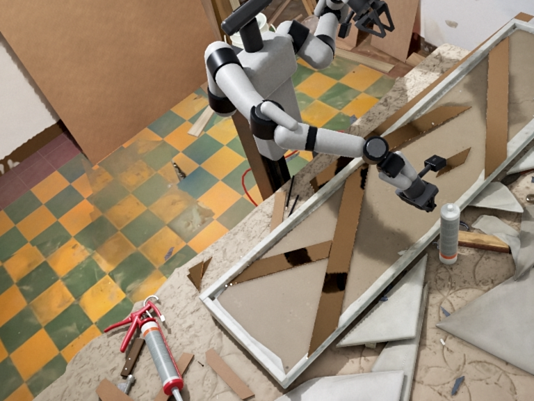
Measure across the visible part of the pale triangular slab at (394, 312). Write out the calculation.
True size ≈ 12.6 cm
Edge pixels: (382, 300), (415, 333)
Apparent size = sqrt((415 - 382)^2 + (333 - 300)^2) = 47 px
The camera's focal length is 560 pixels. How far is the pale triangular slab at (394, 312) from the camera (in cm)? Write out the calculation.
Depth = focal length * true size / apparent size = 560 * 12.6 / 47 = 150.1 cm
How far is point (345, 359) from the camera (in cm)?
146.9
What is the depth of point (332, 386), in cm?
140.5
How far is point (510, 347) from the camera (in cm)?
137.0
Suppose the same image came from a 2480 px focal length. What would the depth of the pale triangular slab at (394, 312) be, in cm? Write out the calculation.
Depth = focal length * true size / apparent size = 2480 * 12.6 / 47 = 664.9 cm
